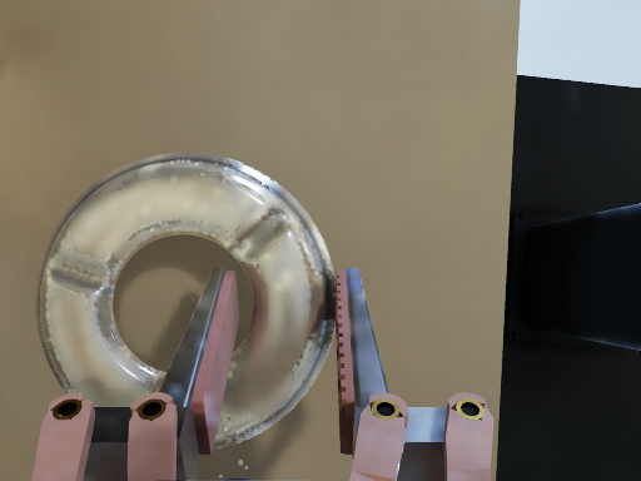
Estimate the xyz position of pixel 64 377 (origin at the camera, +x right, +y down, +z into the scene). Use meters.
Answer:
(-0.083, 0.044, 0.179)

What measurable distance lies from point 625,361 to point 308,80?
2.238 feet

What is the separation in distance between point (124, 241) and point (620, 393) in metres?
0.781

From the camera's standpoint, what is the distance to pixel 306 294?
179mm

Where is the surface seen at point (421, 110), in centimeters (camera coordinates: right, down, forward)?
(5.5, -7.0, 30.0)

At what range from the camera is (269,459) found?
0.282m

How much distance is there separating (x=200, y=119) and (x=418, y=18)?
132 millimetres

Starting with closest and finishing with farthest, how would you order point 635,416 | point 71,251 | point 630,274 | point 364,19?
point 71,251 → point 364,19 → point 630,274 → point 635,416

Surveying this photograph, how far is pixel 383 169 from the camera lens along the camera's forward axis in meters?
0.296

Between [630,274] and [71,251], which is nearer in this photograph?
[71,251]

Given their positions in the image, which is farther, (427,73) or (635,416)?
(635,416)

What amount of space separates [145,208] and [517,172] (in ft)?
2.247

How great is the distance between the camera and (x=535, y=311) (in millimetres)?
706

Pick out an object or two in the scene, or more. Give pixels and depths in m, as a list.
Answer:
- round metal ashtray (104, 244): 0.177 m

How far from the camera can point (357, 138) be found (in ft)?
0.973

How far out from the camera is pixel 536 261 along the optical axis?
0.714 meters

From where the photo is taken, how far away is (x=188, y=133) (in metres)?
0.290

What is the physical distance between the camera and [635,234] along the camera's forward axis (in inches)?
20.40
